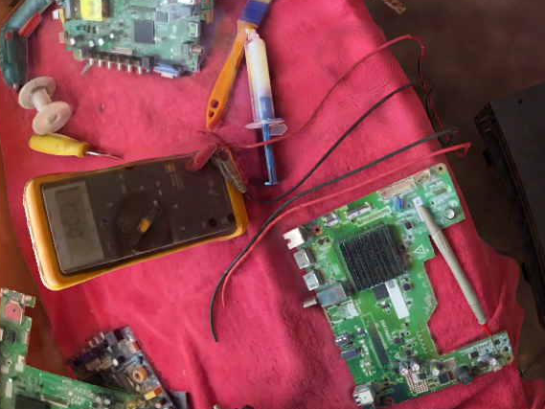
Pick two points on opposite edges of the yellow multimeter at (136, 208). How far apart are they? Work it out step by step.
Physical span ≈ 8.2 cm
Opposite edges: (125, 162), (150, 259)
Apparent span = √((150 − 125)² + (259 − 162)²) = 100 px
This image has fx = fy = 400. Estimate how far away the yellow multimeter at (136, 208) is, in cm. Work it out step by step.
Distance = focal length × physical span ÷ apparent span = 400 × 8.2 ÷ 100 = 32.8 cm
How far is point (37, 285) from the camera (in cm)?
50.6
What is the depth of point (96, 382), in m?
0.477
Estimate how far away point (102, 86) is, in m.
0.415
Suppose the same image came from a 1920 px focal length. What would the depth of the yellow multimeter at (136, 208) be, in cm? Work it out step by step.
Distance = focal length × physical span ÷ apparent span = 1920 × 8.2 ÷ 100 = 157.4 cm
